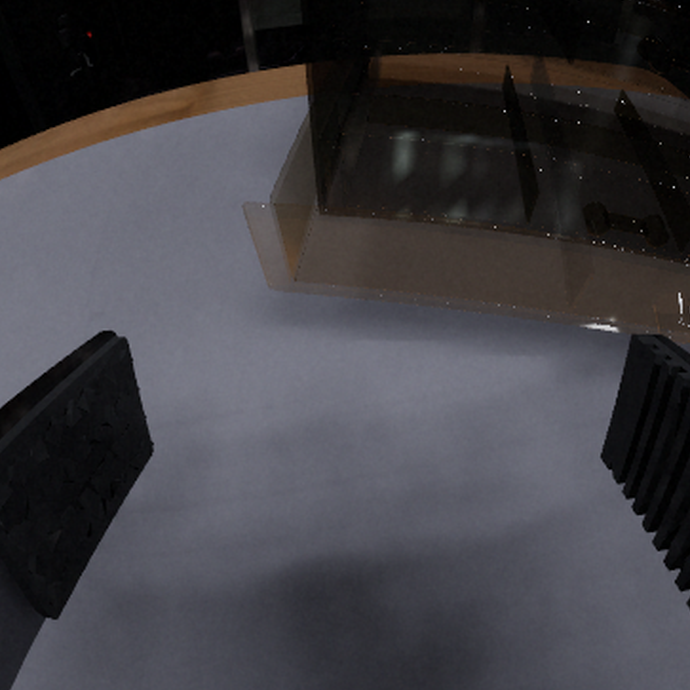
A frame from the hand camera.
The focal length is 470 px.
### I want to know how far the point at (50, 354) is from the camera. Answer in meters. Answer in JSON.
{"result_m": 0.154}

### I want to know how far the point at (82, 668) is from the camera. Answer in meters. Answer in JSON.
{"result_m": 0.096}

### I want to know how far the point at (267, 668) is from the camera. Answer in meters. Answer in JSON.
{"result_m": 0.097}

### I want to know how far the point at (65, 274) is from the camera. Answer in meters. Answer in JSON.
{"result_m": 0.176}

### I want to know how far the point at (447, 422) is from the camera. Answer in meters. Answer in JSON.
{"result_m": 0.132}

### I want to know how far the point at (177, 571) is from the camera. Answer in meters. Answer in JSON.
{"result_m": 0.112}

